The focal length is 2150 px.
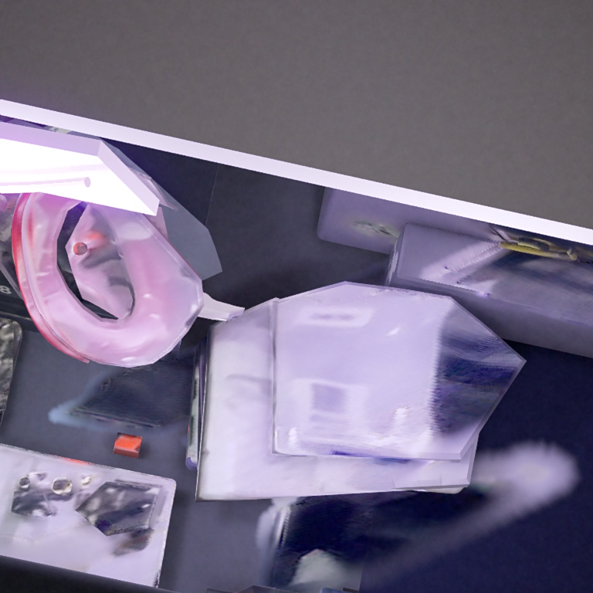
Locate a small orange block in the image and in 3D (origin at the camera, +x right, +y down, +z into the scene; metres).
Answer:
[129,444], at (-0.104, 0.092, 1.344)

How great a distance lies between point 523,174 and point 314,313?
418mm

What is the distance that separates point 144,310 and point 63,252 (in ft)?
0.26

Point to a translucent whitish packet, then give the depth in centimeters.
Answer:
(407, 372), 132.5 centimeters

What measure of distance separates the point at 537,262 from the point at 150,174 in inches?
9.86

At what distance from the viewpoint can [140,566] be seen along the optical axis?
1.31 meters

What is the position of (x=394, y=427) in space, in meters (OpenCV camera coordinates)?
(0.060, 0.080, 1.317)

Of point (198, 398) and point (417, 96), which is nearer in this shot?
point (417, 96)

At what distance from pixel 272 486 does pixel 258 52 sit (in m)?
0.44

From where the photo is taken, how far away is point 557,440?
55.16 inches

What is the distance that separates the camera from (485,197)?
917 millimetres

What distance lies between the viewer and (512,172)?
922mm

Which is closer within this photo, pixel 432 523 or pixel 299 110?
pixel 299 110

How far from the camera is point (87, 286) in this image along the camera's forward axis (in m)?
1.24

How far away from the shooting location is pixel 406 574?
53.53 inches

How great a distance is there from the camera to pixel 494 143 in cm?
92.5

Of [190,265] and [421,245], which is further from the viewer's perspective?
[421,245]

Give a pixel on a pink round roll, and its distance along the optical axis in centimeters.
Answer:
(112, 243), 123.5 centimeters

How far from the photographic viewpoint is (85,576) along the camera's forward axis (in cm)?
81.6

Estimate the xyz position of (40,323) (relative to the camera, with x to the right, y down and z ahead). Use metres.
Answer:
(-0.147, 0.016, 1.234)
